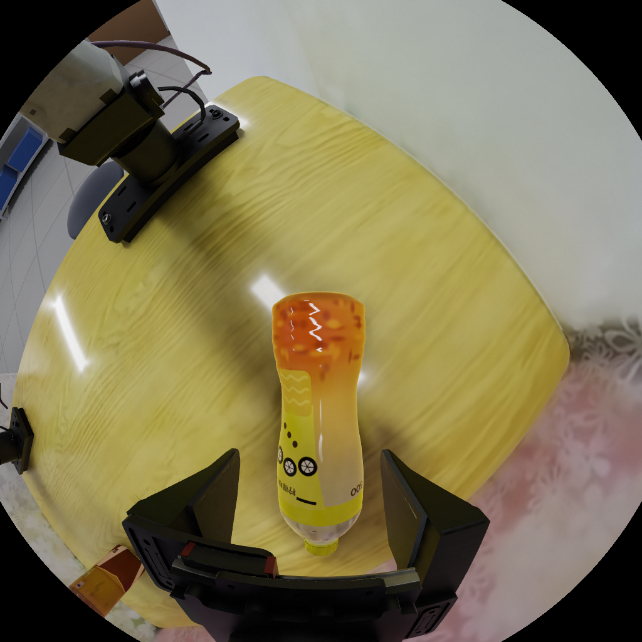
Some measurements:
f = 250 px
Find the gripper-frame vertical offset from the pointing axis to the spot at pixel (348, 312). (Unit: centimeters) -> 9.7 up
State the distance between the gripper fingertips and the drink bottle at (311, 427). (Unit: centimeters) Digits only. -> 2.8
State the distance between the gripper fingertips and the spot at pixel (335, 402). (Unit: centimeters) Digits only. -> 4.6
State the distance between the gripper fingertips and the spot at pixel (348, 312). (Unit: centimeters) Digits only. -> 10.1
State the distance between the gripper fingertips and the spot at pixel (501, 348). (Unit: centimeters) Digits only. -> 21.2
